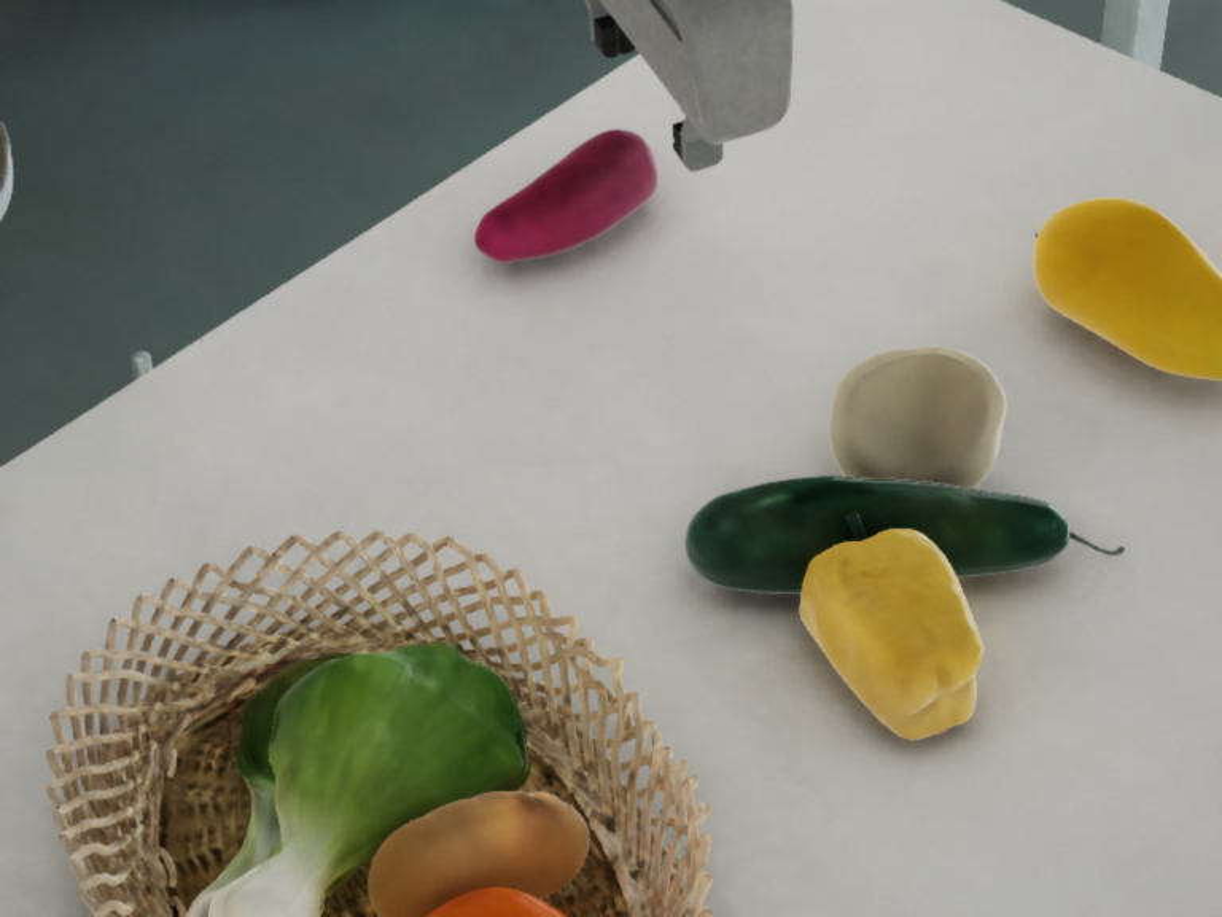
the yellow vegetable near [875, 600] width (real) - 0.2 feet
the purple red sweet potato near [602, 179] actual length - 0.3 feet
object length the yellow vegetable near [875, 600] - 0.3 feet
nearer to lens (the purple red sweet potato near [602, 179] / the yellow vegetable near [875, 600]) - the yellow vegetable
